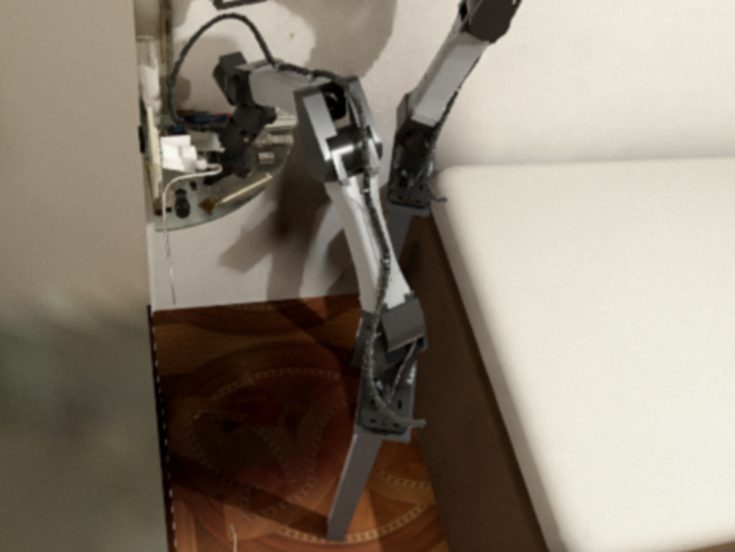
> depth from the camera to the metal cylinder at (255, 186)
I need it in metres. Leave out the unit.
1.4
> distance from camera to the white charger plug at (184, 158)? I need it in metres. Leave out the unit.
1.1
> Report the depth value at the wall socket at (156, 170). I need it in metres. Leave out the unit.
1.1
